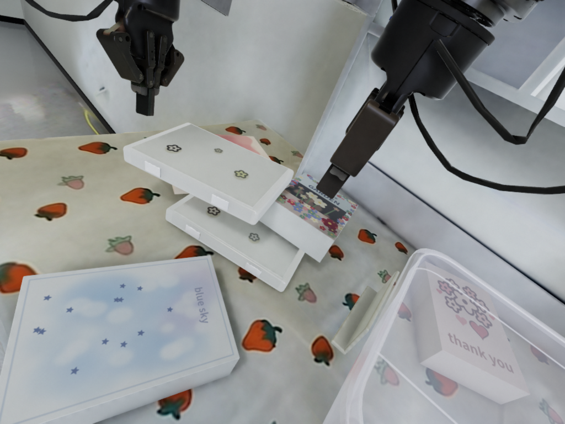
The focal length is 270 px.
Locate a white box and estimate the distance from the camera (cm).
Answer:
[262, 182], 37.2 cm

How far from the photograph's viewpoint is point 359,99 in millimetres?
483

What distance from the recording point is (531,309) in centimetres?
46.3

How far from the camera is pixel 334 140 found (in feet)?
1.735

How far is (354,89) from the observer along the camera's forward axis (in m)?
0.449

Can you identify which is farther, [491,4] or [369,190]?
[369,190]

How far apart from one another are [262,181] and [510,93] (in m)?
0.300

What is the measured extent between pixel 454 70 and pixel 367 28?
0.811 feet

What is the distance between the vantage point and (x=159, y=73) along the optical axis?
377 mm

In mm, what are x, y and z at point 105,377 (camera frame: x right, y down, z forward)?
(-135, 126, 206)

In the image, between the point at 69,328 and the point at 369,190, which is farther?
the point at 369,190

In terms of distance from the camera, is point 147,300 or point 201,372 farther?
point 147,300

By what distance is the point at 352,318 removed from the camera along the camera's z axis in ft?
0.756

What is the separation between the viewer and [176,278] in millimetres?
285

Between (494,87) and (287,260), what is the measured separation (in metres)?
0.322

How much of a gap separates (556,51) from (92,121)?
2.071 meters

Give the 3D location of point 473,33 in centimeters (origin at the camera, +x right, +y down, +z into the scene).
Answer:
(13.1, -12.2, 18.4)

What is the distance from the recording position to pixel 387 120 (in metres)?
0.196
